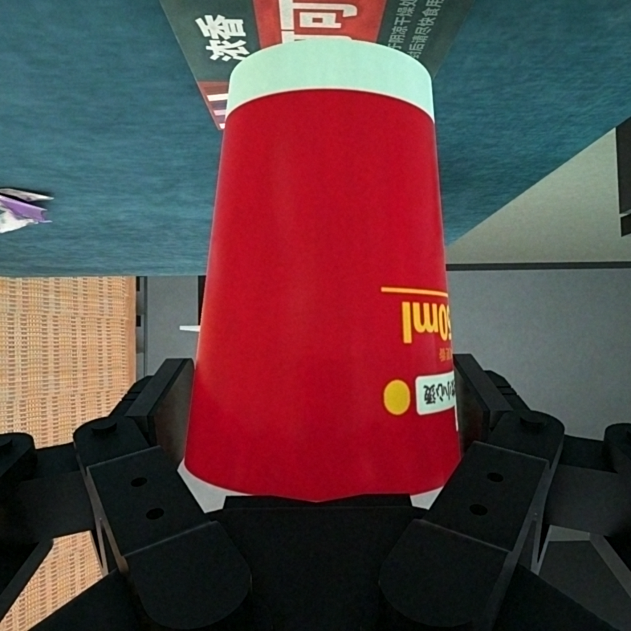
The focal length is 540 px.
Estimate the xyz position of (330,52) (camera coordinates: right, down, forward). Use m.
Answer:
(0.003, -0.058, 0.118)

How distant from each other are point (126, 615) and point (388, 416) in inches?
2.46

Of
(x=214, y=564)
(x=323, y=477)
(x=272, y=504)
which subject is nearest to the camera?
(x=214, y=564)

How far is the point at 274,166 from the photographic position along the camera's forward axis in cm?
11.8

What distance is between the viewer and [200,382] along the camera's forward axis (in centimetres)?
12.8

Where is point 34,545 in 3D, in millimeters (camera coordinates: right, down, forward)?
(-55, 45, 105)

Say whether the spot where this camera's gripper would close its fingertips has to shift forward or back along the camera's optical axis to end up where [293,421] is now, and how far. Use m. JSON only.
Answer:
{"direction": "back", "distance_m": 0.045}

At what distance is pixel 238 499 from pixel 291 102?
0.08 meters

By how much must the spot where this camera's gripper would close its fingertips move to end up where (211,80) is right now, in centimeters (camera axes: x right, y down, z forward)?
(-4.4, -11.7, 6.6)

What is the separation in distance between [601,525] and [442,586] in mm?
62

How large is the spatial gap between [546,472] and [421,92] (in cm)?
9.0

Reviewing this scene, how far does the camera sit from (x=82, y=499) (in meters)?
0.11

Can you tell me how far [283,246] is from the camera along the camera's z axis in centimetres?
11.5

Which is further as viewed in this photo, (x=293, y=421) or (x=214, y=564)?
(x=293, y=421)

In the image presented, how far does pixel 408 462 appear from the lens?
0.374ft

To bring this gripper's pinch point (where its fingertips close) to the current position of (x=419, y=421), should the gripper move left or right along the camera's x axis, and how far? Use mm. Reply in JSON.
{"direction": "right", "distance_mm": 22}

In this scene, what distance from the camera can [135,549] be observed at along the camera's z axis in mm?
69

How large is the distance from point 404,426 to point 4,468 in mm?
77

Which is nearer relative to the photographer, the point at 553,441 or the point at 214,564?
the point at 214,564

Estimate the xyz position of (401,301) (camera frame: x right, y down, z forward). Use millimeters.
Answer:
(19, -3, 117)

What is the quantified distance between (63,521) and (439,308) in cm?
9.2

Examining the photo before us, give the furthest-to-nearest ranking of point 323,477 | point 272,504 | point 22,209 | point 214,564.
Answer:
point 22,209 → point 323,477 → point 272,504 → point 214,564

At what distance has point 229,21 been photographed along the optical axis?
18.1 cm

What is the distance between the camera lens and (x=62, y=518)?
106 millimetres

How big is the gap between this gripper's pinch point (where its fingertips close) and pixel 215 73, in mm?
138

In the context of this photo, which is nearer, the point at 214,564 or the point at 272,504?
the point at 214,564

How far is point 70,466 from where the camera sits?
106 mm
